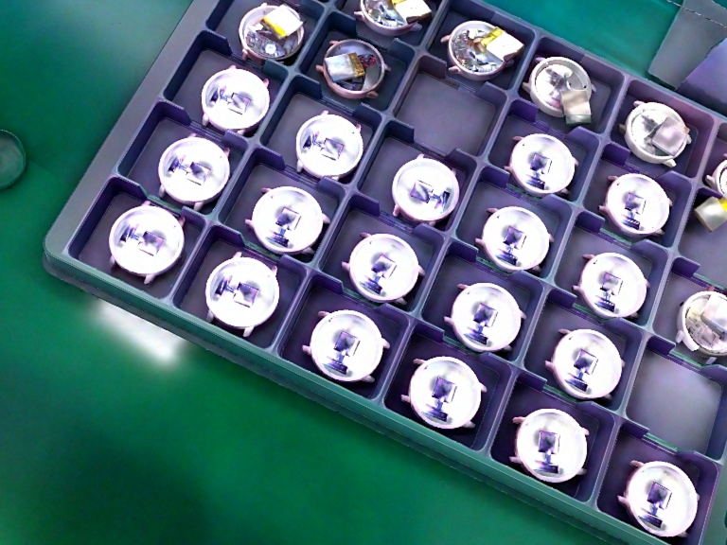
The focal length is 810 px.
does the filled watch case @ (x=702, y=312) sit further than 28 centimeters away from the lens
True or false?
True.
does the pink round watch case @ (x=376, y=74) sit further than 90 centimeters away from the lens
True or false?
False.
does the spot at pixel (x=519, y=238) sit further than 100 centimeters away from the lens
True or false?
False.
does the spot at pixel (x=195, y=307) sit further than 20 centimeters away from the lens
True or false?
True.
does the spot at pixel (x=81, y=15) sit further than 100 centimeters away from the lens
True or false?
False.
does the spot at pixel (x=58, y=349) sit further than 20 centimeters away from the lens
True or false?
True.
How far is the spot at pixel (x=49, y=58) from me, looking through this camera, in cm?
54.2
